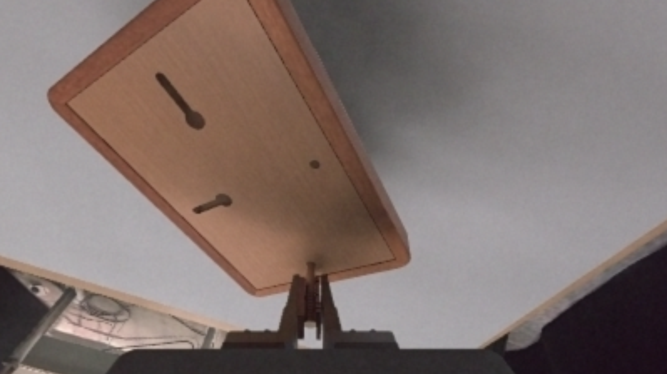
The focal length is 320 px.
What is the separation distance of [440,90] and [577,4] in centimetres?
7.7

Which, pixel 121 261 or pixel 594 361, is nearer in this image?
pixel 121 261

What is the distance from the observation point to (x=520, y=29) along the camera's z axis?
0.193 m

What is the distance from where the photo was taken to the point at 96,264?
37.3cm

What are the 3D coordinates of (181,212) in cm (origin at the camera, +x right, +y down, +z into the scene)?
(-9.0, 1.5, 17.9)

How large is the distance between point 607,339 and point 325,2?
1.377 m

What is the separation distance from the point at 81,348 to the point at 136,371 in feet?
5.821

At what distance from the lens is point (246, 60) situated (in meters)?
0.123

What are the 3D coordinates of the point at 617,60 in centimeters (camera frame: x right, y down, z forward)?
(16.2, -7.2, 19.9)

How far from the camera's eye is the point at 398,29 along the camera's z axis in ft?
0.646

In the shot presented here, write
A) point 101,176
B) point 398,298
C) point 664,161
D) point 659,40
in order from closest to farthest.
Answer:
point 659,40 < point 664,161 < point 101,176 < point 398,298

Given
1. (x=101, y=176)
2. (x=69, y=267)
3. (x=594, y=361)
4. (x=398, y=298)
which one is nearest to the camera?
(x=101, y=176)

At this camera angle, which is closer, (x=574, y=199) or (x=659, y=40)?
(x=659, y=40)

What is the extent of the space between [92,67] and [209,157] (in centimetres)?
5.9

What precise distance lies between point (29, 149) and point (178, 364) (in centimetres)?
30.7

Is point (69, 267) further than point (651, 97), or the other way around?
point (69, 267)

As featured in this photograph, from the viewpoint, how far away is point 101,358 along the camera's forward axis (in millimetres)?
1324

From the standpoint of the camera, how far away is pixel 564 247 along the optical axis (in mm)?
287

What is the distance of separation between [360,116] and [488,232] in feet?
0.513

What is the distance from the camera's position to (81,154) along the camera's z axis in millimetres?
273

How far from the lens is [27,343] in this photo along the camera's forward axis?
4.050 ft

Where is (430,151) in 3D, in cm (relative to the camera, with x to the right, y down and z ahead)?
(7.1, -2.6, 24.3)

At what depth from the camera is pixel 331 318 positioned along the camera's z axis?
140 millimetres
